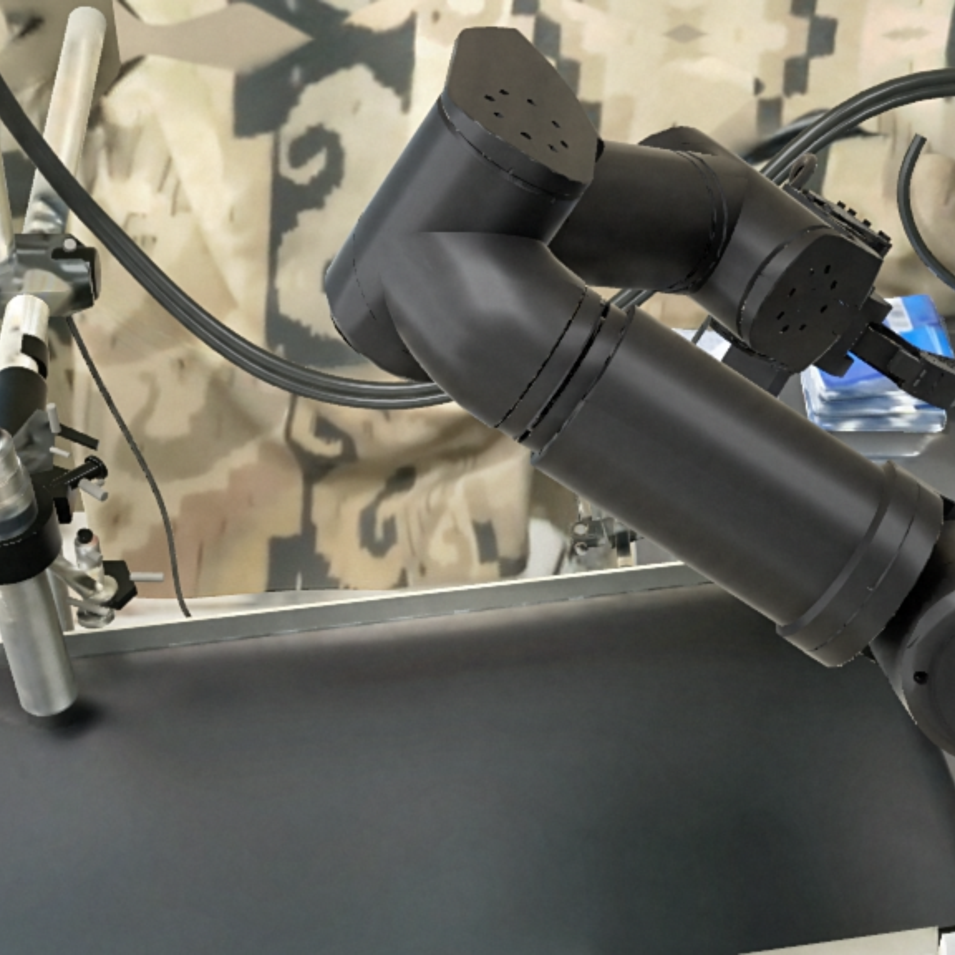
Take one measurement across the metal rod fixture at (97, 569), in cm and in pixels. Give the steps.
Physical size ≈ 5.4 cm
Opposite edges: (74, 539), (125, 604)
Apparent size = √((125 − 74)² + (604 − 539)²) = 83 px
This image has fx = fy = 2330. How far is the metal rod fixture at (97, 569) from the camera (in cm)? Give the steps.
Depth = focal length × physical size ÷ apparent size = 2330 × 5.4 ÷ 83 = 151.6 cm
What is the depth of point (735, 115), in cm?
180.2
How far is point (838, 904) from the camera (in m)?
1.43
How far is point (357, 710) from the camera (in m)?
1.52
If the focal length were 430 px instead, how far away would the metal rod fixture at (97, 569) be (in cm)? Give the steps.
Depth = focal length × physical size ÷ apparent size = 430 × 5.4 ÷ 83 = 28.0 cm
